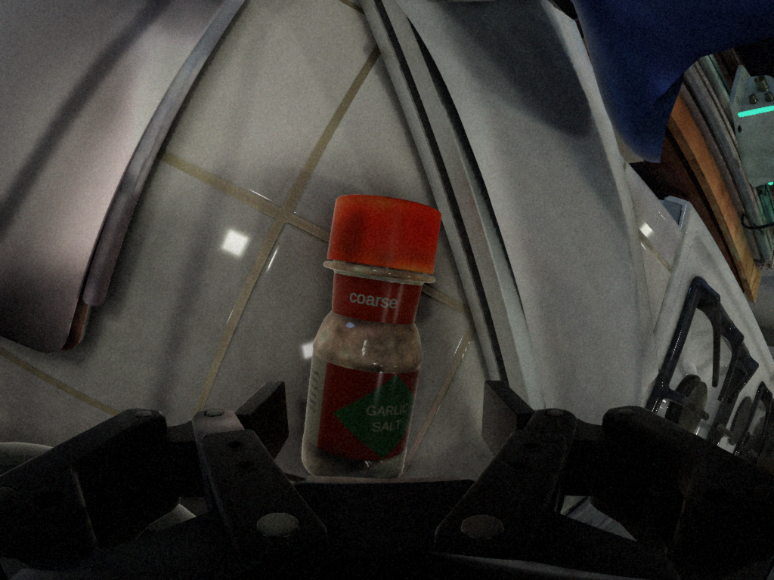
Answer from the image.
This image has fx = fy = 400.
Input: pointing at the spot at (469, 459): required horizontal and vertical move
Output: 48 millimetres to the right, 59 millimetres down
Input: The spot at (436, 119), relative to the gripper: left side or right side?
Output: Right
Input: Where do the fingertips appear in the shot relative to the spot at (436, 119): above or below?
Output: Below
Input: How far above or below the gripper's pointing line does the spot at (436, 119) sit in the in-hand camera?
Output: 111 millimetres up
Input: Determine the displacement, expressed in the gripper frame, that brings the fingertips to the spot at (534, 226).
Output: 60 millimetres to the right, 68 millimetres up, 11 millimetres forward
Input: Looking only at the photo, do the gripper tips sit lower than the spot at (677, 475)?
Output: No
